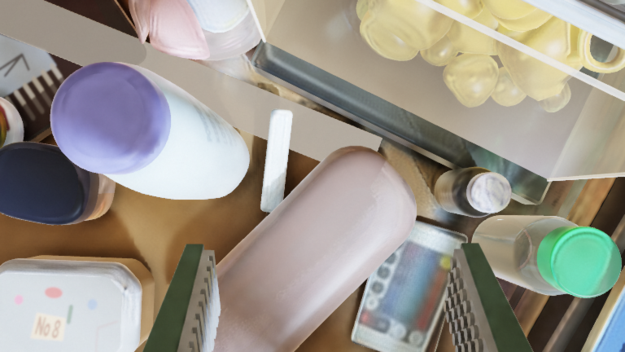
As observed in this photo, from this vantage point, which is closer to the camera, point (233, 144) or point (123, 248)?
point (233, 144)

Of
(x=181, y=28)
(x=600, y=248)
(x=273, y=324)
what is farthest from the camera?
(x=273, y=324)

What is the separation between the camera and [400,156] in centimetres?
37.9

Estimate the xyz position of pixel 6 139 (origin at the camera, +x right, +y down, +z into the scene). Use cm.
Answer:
(-18.4, -2.2, 35.6)

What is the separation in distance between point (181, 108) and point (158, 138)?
0.081 ft

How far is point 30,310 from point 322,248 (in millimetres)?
168

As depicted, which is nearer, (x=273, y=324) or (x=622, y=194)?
(x=273, y=324)

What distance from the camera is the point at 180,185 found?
0.25 m

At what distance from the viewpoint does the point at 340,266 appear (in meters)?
0.33

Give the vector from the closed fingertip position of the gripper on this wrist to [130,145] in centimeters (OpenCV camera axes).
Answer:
(-7.2, -3.7, 4.9)

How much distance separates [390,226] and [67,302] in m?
0.19

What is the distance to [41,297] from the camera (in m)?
0.33

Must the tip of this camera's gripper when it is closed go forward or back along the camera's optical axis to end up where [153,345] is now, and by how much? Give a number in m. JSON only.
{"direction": "back", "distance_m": 0.039}

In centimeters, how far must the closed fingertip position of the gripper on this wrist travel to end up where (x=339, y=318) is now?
21.9

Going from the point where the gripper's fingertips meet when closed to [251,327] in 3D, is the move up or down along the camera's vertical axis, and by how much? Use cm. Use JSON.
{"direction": "down", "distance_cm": 5.8}

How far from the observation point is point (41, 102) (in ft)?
1.22

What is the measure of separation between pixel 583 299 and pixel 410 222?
0.350ft

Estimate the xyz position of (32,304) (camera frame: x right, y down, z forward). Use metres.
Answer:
(-0.158, 0.072, 0.334)

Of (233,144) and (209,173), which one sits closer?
(209,173)

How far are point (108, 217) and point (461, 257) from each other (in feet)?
0.93

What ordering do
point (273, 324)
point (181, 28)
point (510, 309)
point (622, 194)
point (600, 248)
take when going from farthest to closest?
1. point (622, 194)
2. point (273, 324)
3. point (181, 28)
4. point (600, 248)
5. point (510, 309)

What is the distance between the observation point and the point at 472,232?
1.235 feet

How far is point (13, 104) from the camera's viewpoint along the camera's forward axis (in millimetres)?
371

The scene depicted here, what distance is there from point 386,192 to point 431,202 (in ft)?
0.18

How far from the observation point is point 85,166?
218 mm

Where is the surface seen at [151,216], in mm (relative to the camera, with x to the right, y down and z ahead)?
(-103, 26, 381)

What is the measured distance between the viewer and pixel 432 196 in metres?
0.38
